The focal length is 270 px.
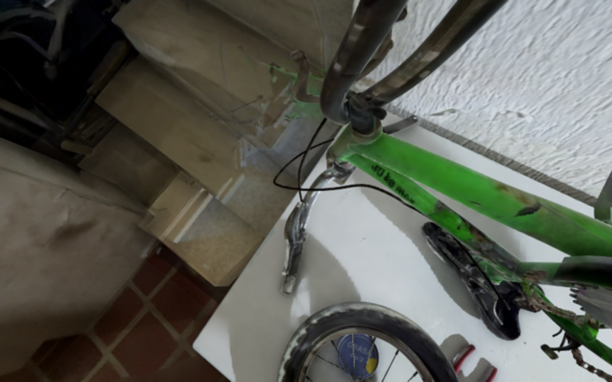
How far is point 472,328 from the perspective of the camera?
491mm

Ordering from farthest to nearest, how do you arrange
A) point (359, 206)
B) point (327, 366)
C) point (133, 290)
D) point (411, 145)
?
point (133, 290) → point (359, 206) → point (327, 366) → point (411, 145)

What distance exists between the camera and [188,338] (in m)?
1.367

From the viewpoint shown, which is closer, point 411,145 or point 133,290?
point 411,145

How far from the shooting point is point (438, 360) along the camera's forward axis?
0.395m

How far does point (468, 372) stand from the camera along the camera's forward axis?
1.540ft

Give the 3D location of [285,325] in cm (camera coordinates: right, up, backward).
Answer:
(-3.9, -25.9, -51.8)

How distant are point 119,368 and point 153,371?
0.583 ft

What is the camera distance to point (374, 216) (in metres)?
0.573

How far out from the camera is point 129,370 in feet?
4.403

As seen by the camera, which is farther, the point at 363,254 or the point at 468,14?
the point at 363,254

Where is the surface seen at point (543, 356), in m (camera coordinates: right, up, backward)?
(0.414, -0.289, -0.468)

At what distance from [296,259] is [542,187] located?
0.535m

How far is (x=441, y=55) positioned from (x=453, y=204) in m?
0.434

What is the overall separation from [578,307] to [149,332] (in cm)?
167.3

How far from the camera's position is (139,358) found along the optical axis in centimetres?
135.6

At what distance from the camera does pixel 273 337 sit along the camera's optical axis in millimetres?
513

